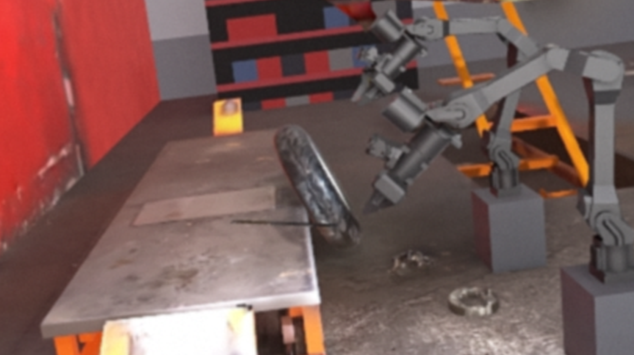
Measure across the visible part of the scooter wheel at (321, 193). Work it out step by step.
True size: about 39.8 cm
Edges: (281, 126), (354, 248)
Apparent size = sqrt((354 - 281)^2 + (248 - 126)^2) = 142 px
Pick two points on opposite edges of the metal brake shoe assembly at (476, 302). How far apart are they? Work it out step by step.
True size: about 11.2 cm
Edges: (448, 302), (498, 302)
Apparent size = 498 - 448 = 50 px
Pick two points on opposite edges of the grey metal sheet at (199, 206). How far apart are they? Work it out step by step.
True size: about 39.2 cm
Edges: (137, 214), (273, 197)
Apparent size = sqrt((273 - 137)^2 + (214 - 197)^2) = 137 px
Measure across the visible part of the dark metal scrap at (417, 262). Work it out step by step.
True size: about 10.9 cm
Edges: (394, 262), (435, 262)
Apparent size = 435 - 394 = 41 px
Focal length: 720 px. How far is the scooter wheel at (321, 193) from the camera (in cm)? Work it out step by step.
Distance from the camera = focal length * true size / apparent size = 720 * 39.8 / 142 = 201.8 cm
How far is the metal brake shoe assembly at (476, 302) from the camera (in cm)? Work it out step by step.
Distance from the camera = focal length * true size / apparent size = 720 * 11.2 / 50 = 161.3 cm
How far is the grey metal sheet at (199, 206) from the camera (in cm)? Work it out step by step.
Distance from the camera = focal length * true size / apparent size = 720 * 39.2 / 137 = 206.0 cm
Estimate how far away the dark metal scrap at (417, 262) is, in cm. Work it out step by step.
Distance from the camera = focal length * true size / apparent size = 720 * 10.9 / 41 = 191.4 cm
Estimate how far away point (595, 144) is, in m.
1.26
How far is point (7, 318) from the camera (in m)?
1.93
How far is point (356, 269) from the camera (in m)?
1.98
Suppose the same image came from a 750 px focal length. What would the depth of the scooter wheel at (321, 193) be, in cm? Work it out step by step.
Distance from the camera = focal length * true size / apparent size = 750 * 39.8 / 142 = 210.2 cm
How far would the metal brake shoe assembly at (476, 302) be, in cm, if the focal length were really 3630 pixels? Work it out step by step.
Distance from the camera = focal length * true size / apparent size = 3630 * 11.2 / 50 = 813.1 cm
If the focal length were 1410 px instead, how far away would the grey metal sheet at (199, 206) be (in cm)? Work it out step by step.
Distance from the camera = focal length * true size / apparent size = 1410 * 39.2 / 137 = 403.4 cm
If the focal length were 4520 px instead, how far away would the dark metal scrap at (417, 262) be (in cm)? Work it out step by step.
Distance from the camera = focal length * true size / apparent size = 4520 * 10.9 / 41 = 1201.7 cm
